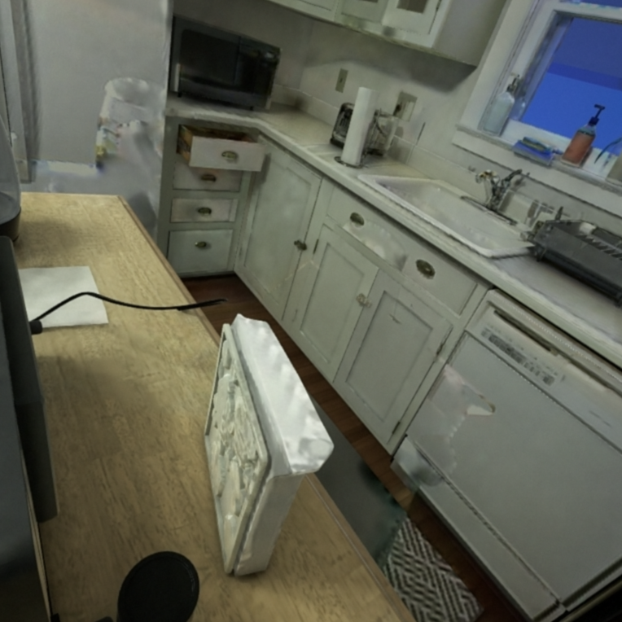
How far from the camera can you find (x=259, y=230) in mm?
2144

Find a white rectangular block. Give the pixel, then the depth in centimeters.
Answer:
(225, 457), 36.3 centimeters

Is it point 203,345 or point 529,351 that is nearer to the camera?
point 203,345

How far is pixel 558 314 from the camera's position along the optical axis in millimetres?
1004

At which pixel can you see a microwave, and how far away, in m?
(224, 68), 1.914 m

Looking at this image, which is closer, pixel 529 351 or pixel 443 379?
pixel 529 351

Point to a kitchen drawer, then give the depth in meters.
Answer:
[194,254], 2.195 meters

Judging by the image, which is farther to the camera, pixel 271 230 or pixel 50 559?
pixel 271 230

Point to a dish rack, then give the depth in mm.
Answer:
[580,257], 1209 mm

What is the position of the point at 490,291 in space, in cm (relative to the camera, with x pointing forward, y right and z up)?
(115.2, 50.2, 5.6)

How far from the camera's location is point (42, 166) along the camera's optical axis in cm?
145.1

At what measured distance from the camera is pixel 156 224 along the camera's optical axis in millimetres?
1839

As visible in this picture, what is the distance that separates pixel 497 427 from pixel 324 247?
0.94m

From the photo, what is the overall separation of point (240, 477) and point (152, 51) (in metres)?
1.62

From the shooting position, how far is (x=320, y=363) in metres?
1.85

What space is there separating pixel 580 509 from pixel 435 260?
0.76m

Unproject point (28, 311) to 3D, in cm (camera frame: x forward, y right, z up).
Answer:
(54.2, -37.1, -0.1)

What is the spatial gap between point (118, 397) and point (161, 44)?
4.805 ft

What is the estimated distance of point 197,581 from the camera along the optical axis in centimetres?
25.3

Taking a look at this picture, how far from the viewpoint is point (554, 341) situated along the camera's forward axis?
1030mm

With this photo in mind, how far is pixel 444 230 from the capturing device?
1.29m
